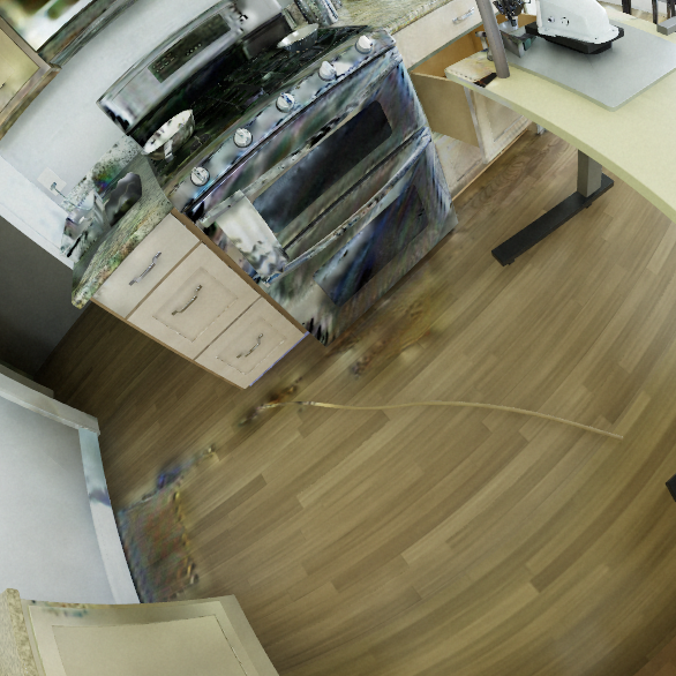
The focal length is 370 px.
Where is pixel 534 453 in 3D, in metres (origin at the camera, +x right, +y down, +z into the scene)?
(0.620, 0.373, 1.035)

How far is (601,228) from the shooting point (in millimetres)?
1209

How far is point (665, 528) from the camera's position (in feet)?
2.380

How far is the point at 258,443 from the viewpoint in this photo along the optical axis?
4.867 ft

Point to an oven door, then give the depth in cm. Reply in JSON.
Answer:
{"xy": [393, 211], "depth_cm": 121.3}

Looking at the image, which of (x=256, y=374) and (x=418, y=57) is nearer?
(x=418, y=57)

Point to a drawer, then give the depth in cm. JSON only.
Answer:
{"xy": [175, 307], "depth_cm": 107.0}

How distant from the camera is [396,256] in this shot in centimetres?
136.7

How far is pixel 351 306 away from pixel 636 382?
1070 millimetres

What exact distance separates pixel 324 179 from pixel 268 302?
470mm

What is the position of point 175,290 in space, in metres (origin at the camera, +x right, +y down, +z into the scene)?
(-0.477, -0.137, 1.025)

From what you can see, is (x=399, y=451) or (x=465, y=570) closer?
(x=465, y=570)

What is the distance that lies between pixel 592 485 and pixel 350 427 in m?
0.868

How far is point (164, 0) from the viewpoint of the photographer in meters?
0.862

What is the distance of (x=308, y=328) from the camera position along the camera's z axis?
4.411 ft

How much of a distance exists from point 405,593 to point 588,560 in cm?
57.8

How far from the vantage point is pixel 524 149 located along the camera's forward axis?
153.7 cm

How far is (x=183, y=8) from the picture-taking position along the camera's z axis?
3.030 ft

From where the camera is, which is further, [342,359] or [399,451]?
[342,359]

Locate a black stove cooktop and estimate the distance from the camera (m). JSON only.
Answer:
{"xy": [219, 99], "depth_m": 0.937}
